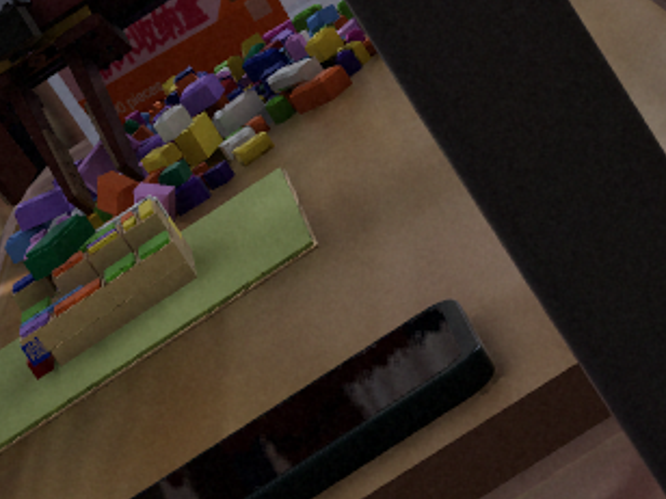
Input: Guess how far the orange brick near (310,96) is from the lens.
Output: 4.7 feet
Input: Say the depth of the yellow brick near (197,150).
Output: 4.7 feet
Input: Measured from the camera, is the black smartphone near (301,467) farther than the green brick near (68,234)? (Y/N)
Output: N
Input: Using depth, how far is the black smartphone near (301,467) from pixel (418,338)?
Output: 0.2 feet
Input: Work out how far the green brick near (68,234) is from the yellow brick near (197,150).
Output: 0.6 feet
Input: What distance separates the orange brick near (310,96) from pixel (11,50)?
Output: 0.5 feet
